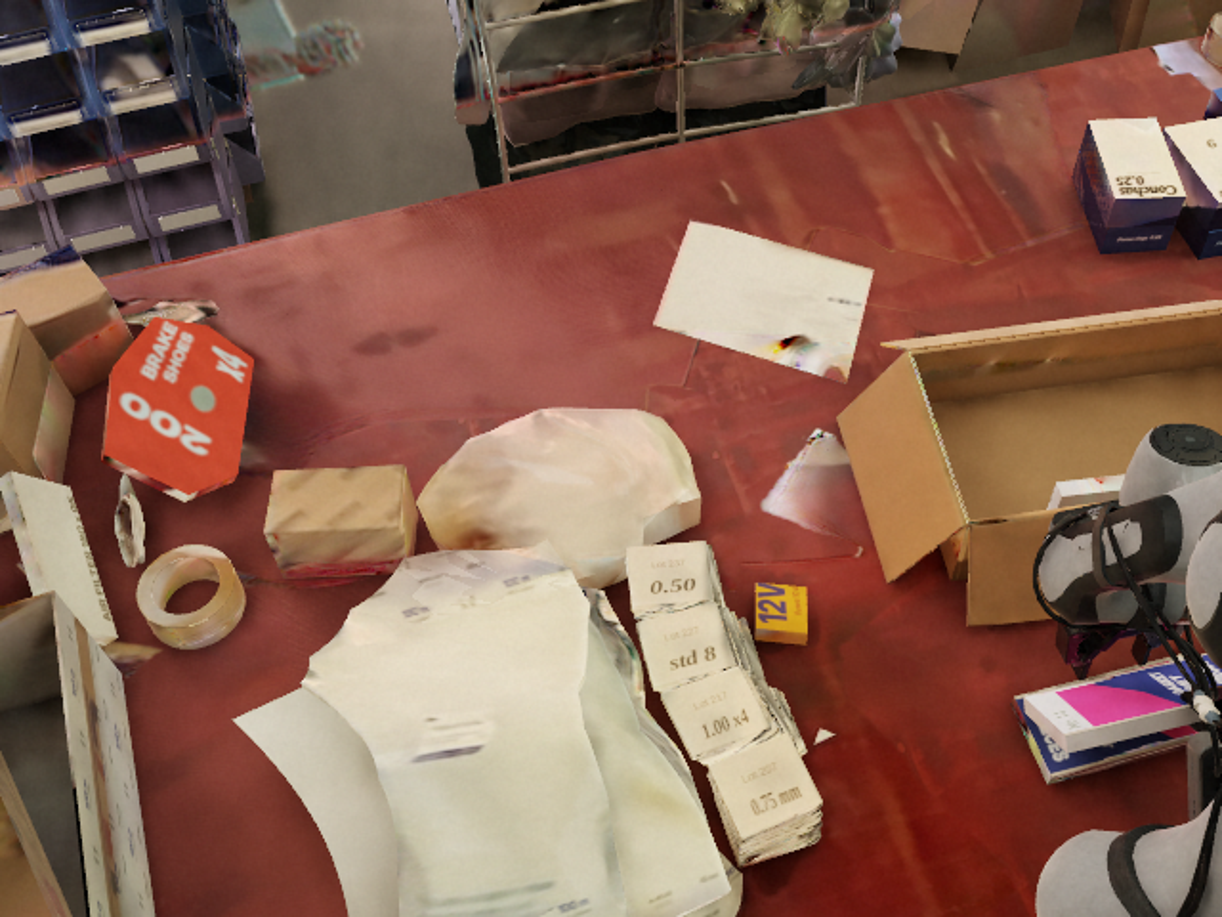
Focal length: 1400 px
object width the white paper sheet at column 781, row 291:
0.27 meters
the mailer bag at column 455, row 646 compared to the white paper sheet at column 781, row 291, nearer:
the mailer bag
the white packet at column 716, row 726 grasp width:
0.09 meters
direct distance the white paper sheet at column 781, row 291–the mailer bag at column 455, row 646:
0.76 meters
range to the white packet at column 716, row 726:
1.43 meters
